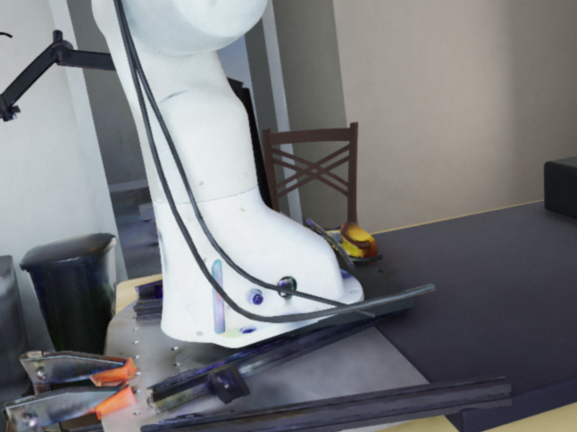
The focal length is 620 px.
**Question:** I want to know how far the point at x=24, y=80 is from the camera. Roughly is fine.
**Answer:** 39 in.

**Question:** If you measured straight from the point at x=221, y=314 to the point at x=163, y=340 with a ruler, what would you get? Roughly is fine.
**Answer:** 5 in.

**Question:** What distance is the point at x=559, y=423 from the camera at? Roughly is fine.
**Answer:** 19 in.

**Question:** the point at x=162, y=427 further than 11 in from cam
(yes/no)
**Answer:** Yes.

